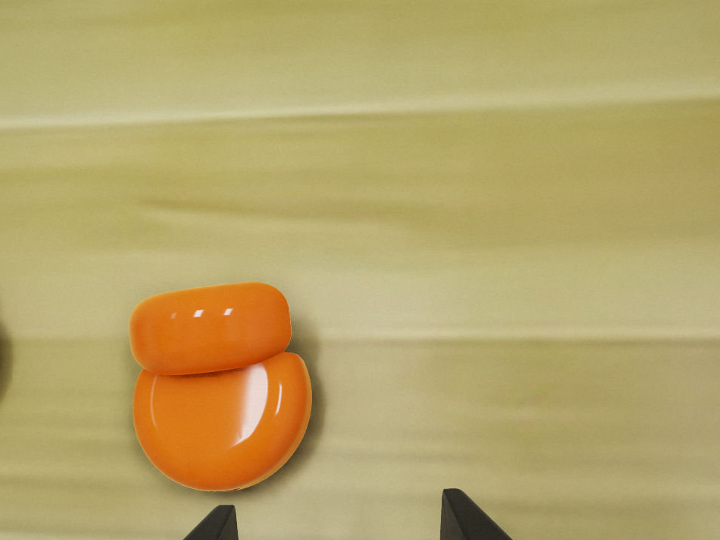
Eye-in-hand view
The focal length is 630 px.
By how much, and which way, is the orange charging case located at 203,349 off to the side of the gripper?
left 3.4cm

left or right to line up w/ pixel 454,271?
right

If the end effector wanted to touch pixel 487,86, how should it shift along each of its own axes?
right 5.2cm / up 6.1cm / forward 14.3cm

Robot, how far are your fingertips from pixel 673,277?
13.3cm

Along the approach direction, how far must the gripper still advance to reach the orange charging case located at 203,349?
5.7cm

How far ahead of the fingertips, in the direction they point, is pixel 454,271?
9.9cm

